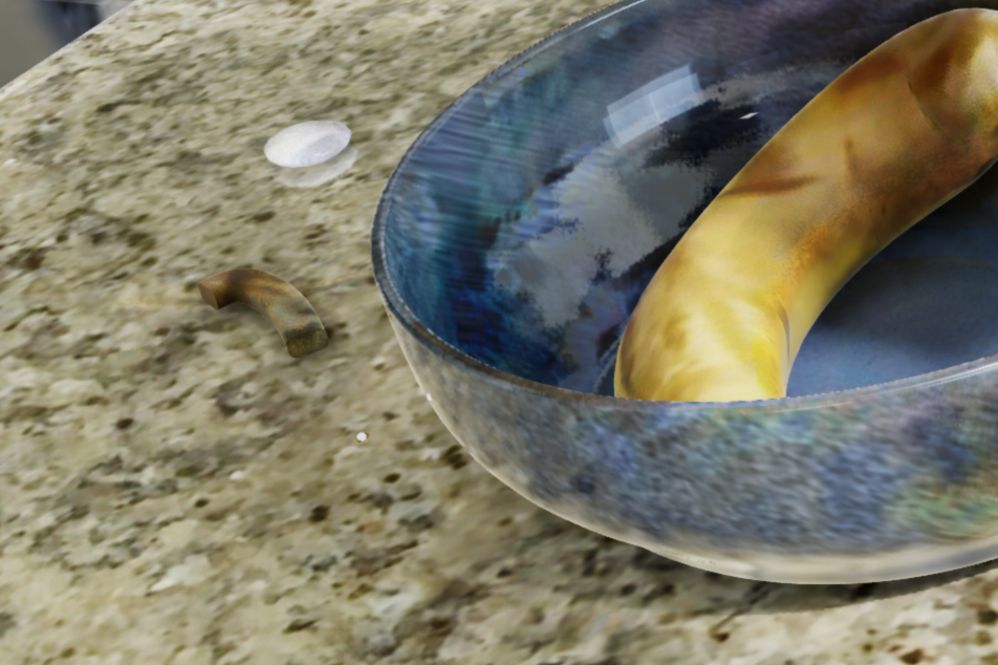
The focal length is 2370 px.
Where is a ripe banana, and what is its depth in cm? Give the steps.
Position in the image: (923, 111)
Endpoints: (758, 152), (874, 256)
Size in pixels = sqrt((874 - 758)^2 + (256 - 152)^2) = 156 px
Physical size ≈ 3.4 cm
Distance from the camera = focal length * physical size / size in pixels = 2370 * 3.4 / 156 = 51.7 cm
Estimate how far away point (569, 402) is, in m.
0.40
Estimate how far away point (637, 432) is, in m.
0.39
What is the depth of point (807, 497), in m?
0.39
